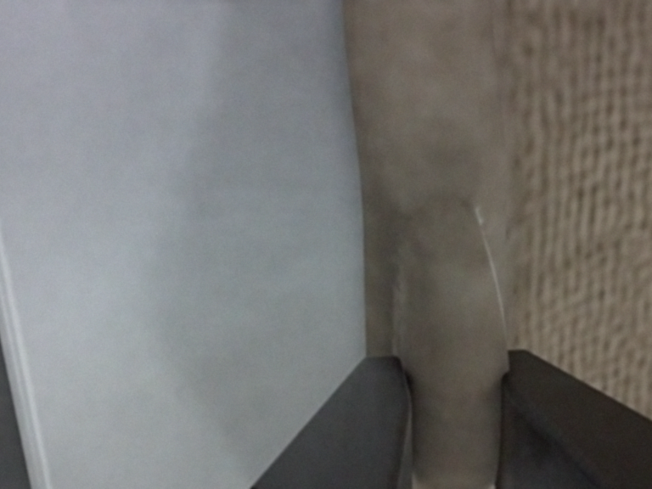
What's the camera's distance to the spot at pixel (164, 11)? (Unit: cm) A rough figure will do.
12 centimetres.
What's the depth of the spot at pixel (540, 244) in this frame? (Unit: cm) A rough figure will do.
12 centimetres.
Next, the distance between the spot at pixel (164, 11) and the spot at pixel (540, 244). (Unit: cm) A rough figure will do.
5 centimetres.
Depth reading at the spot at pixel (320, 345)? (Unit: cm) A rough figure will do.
14 centimetres.
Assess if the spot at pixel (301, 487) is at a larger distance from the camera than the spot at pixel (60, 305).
No.
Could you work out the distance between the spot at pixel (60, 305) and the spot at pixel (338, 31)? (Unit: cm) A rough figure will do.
5 centimetres.
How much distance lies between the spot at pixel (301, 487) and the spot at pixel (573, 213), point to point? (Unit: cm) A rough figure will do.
6 centimetres.
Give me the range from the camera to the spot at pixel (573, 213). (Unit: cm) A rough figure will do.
12 centimetres.
